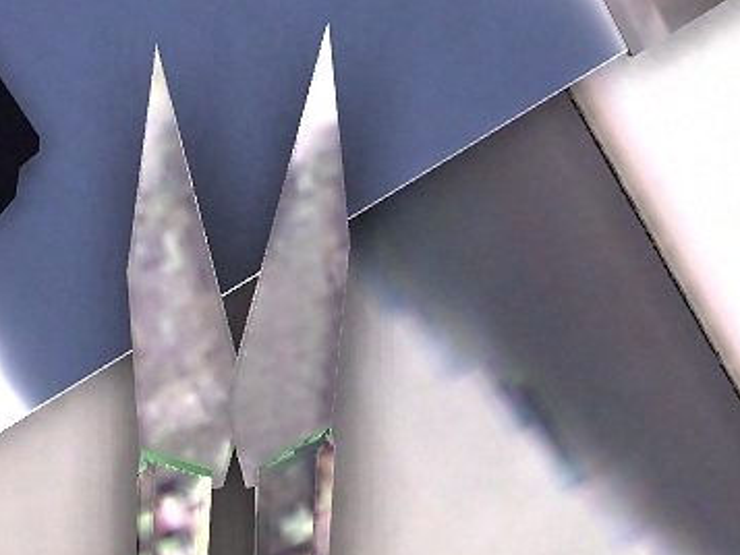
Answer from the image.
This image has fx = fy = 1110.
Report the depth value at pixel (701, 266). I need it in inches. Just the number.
4.5
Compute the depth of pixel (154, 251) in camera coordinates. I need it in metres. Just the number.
0.100
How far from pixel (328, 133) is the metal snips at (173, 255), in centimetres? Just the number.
1.8
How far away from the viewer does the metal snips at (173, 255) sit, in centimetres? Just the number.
10.0
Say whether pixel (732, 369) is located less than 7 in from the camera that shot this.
Yes
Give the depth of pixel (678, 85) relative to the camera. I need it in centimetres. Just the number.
11.1
